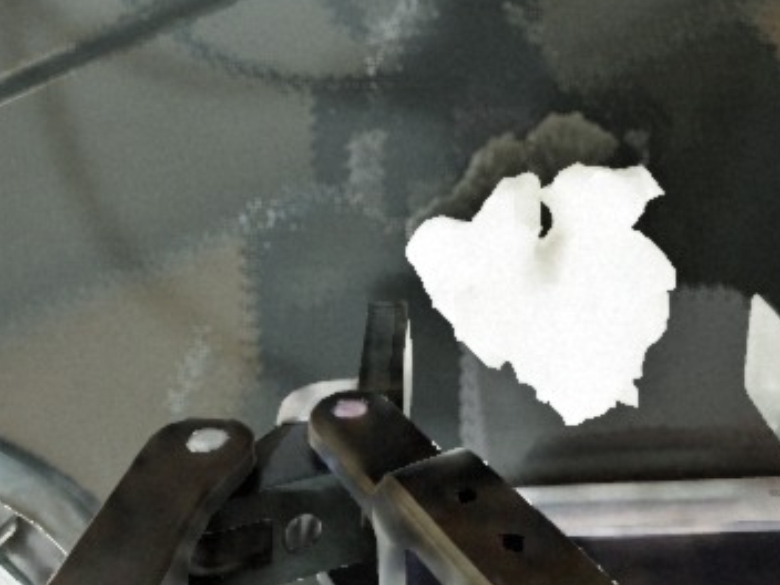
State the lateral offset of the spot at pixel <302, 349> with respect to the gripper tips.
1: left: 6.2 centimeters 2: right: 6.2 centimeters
1: left: 6.2 centimeters
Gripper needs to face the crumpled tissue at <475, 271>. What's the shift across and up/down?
Left: 1.8 centimeters; up: 0.5 centimeters
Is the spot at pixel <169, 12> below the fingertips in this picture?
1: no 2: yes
1: no
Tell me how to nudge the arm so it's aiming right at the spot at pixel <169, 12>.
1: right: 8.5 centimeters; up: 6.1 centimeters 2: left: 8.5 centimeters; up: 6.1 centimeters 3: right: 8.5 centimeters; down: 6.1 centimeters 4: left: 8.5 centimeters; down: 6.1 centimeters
2: left: 8.5 centimeters; up: 6.1 centimeters
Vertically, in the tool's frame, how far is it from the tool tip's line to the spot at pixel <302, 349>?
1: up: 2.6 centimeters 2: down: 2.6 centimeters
2: down: 2.6 centimeters
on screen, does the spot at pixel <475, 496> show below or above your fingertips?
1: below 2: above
1: below
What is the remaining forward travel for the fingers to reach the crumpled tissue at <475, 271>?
1.9 centimeters
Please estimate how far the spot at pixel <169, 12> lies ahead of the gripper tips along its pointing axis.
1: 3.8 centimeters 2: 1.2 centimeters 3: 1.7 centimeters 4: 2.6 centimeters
1: 3.8 centimeters
